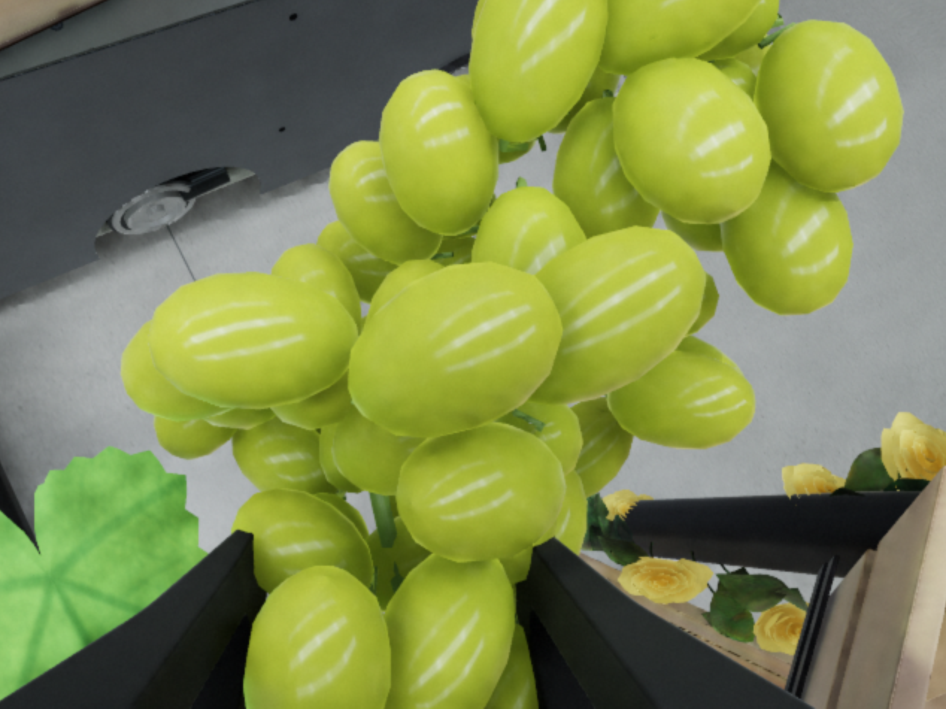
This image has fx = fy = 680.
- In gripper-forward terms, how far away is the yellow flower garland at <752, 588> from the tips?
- 0.18 m along the approach axis.
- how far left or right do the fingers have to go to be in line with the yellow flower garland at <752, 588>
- It's 0.19 m to the right.
